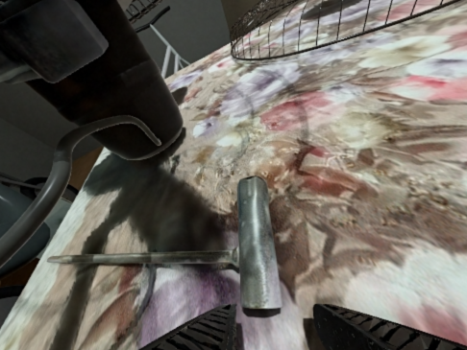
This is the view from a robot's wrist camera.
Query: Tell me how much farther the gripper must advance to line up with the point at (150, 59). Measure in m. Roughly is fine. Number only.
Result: 0.07
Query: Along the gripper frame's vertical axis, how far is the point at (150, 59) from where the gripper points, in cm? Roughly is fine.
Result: up by 22
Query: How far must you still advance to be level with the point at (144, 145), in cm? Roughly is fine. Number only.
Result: 10
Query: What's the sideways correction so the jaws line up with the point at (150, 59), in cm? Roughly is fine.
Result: left by 11
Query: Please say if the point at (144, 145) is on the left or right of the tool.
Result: left
